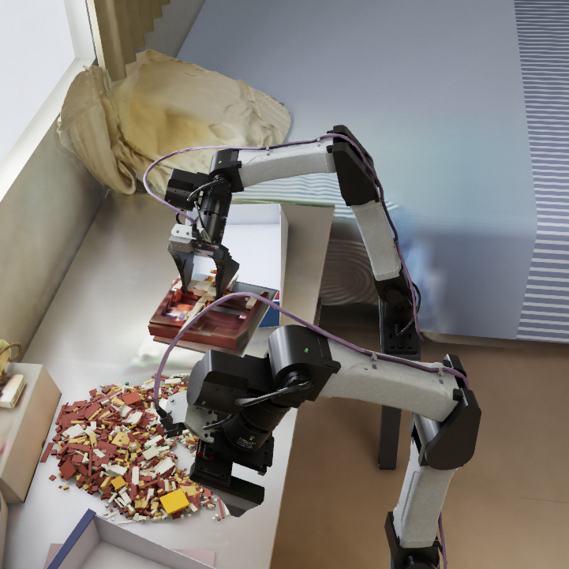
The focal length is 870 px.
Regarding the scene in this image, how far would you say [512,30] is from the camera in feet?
9.95

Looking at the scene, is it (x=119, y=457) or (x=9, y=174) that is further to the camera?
(x=9, y=174)

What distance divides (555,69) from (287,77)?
84.2cm

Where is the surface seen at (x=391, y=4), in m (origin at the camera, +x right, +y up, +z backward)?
(0.387, 1.021, -3.234)

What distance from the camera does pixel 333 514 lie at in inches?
81.70

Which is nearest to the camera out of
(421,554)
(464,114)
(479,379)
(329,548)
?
(421,554)

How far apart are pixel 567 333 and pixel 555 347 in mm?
110

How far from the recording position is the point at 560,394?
2.36 meters

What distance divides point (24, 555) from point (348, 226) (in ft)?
3.89

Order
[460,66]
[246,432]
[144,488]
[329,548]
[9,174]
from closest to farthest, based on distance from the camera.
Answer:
1. [246,432]
2. [144,488]
3. [9,174]
4. [329,548]
5. [460,66]

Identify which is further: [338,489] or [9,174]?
[338,489]

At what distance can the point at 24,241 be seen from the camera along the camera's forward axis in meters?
1.88

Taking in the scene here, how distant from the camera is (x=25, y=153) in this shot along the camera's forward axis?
1.89 m

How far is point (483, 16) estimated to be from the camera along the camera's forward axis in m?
3.13

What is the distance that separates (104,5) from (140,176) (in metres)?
0.48

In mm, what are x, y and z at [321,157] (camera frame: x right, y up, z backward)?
(67, 230, -1590)

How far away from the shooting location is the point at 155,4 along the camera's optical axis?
250.7 centimetres

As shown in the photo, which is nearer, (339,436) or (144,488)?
(144,488)

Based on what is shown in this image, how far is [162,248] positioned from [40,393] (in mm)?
562

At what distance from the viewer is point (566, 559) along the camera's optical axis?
6.467 feet

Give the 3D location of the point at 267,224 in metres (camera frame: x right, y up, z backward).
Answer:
(-0.042, 0.149, -2.167)

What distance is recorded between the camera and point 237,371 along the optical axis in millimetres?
1027

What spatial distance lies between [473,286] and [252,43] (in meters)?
1.26
